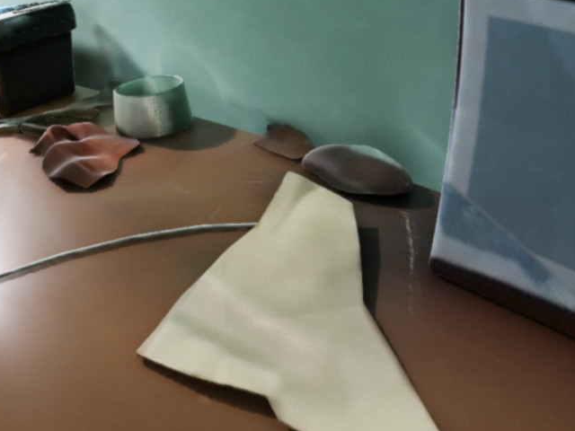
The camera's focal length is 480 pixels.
(1) What's the range from the camera to the small white cup at x=145, y=99?
Solution: About 319 millimetres.
(2) How do the thin wire at x=248, y=225 and the beige cloth at x=272, y=289 compare, which is closer to the camera?
Solution: The beige cloth.
(3) Is it point x=570, y=118 or point x=269, y=288 that's closer to the camera?
Solution: Point x=570, y=118.
